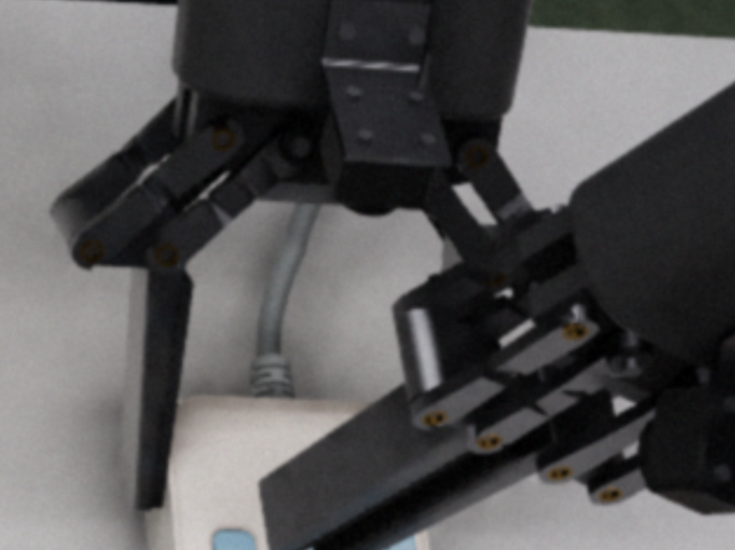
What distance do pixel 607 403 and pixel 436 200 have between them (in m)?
0.079

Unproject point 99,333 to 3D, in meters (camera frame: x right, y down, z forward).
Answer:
(-0.073, 0.016, 0.982)

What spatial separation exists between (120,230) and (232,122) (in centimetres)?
3.9

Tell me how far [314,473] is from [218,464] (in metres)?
0.068

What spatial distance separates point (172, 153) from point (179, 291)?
0.037 metres

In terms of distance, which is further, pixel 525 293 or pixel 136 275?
pixel 136 275

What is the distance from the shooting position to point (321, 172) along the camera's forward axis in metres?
0.915

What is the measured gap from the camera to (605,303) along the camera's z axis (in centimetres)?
79.1

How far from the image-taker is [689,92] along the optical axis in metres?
1.082

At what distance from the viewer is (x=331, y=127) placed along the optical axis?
88.5 cm

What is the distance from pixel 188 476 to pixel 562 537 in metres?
0.117

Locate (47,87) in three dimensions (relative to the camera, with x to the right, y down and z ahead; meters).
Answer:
(-0.091, -0.053, 1.020)

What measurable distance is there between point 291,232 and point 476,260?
17.6cm

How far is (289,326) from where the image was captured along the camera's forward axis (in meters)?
1.000

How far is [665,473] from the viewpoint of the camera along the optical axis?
0.798 metres

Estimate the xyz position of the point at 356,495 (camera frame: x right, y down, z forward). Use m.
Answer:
(-0.003, 0.053, 0.860)

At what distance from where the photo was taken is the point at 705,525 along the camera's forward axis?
100.3 centimetres

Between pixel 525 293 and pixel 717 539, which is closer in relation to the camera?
pixel 525 293

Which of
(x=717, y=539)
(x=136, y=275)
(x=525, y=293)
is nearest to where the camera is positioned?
(x=525, y=293)

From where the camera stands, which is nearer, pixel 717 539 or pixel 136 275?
pixel 136 275

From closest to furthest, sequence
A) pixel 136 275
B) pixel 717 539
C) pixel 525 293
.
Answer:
pixel 525 293 → pixel 136 275 → pixel 717 539

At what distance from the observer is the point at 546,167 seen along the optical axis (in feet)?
3.455

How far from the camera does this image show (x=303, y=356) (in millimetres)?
996
